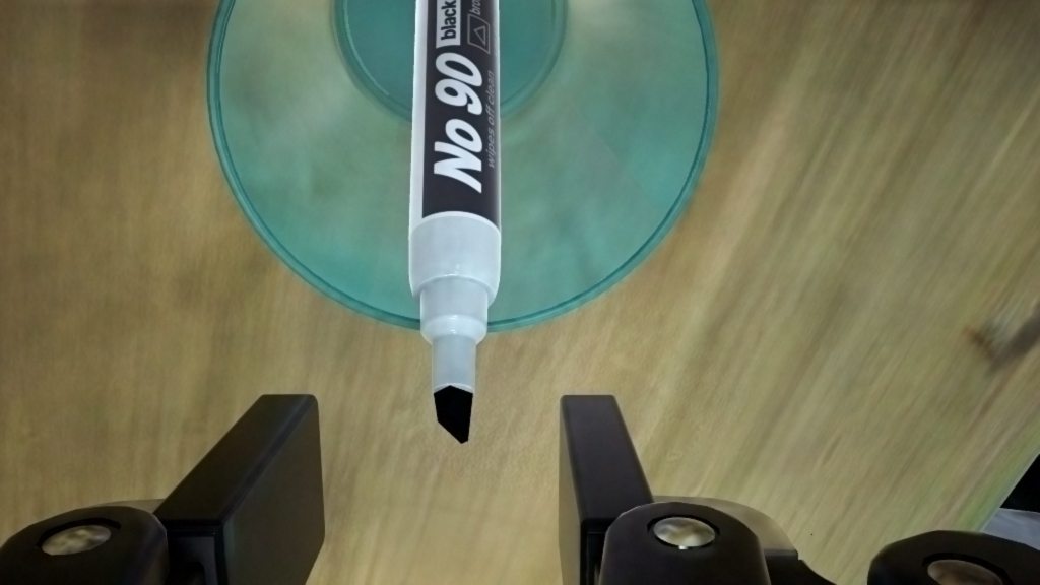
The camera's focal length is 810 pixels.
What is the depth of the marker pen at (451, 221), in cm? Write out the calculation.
Real size ≈ 1.6 cm
Edges: (409, 221), (500, 221)
Size in pixels = 500 - 409 = 91 px
Depth = focal length × real size / size in pixels = 810 × 1.6 / 91 = 14.2 cm
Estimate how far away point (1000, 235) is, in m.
0.24
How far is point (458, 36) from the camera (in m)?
0.16
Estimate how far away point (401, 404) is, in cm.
25.2
